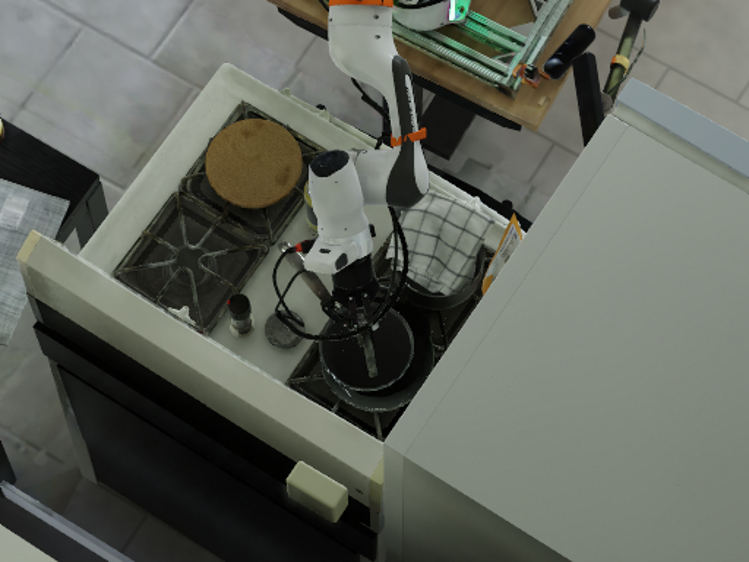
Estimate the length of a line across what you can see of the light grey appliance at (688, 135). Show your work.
Real size: about 7.7 cm
Endpoints: (678, 153), (701, 114)
Apparent size = sqrt((701 - 678)^2 + (153 - 114)^2) = 45 px
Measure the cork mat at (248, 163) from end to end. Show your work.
Real size: about 18.3 cm
Endpoints: (204, 163), (302, 163)
Apparent size = 302 - 204 = 98 px
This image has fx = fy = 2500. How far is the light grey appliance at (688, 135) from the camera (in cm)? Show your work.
Depth = focal length * real size / apparent size = 2500 * 7.7 / 45 = 427.8 cm
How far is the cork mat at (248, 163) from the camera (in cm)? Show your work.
Depth = focal length * real size / apparent size = 2500 * 18.3 / 98 = 466.8 cm
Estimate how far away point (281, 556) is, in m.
4.982
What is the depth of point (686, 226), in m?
3.982
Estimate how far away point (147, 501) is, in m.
5.293
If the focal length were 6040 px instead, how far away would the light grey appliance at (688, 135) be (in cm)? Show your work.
Depth = focal length * real size / apparent size = 6040 * 7.7 / 45 = 1033.5 cm
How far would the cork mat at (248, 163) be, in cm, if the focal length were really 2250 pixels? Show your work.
Depth = focal length * real size / apparent size = 2250 * 18.3 / 98 = 420.2 cm
